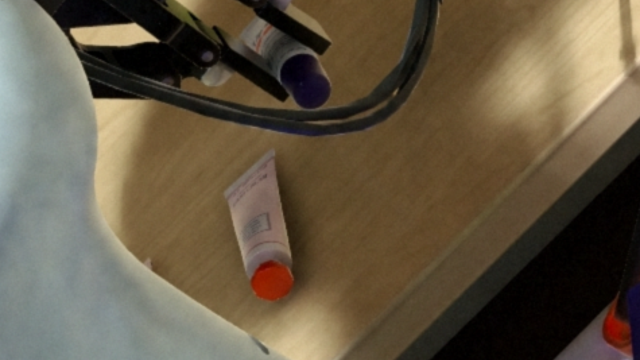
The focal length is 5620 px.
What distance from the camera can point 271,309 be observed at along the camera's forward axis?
2300 mm

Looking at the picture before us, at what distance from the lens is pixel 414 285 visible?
7.331ft

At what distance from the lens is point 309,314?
89.68 inches

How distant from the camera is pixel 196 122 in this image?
7.895 ft

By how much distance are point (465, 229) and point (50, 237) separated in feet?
1.518

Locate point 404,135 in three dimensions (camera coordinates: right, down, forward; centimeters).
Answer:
(3.5, -1.8, 228.5)

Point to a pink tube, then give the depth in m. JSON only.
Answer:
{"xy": [262, 220], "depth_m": 2.307}

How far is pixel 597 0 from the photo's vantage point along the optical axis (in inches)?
87.68

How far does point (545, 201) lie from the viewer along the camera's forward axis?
2.222m

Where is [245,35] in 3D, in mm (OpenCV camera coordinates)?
(-31, -60, 2325)

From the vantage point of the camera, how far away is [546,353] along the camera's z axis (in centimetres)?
336.1

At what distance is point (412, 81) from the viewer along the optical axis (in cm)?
206.5
